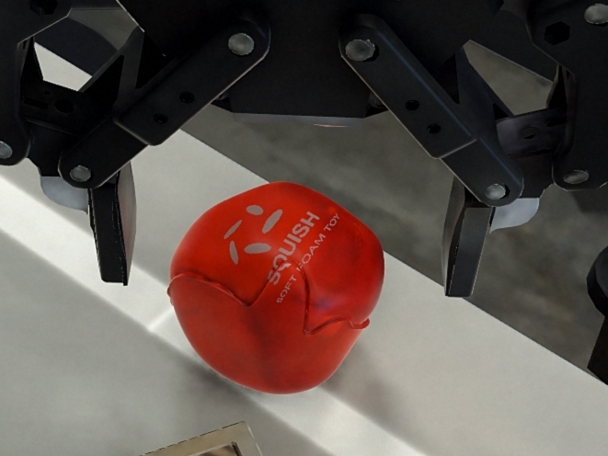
Would you say pixel [538, 256] is behind the red toy at [271, 286], depth-wise, from the camera's view?
(A) Yes
(B) No
(A) Yes

I want to know how far pixel [408, 196] is from the camera.
(A) 1.637 m
(B) 2.940 m
(A) 1.637 m

Measure pixel [459, 135] to the red toy at [271, 286], straight line.
(A) 0.138 m
(B) 0.070 m
(B) 0.070 m

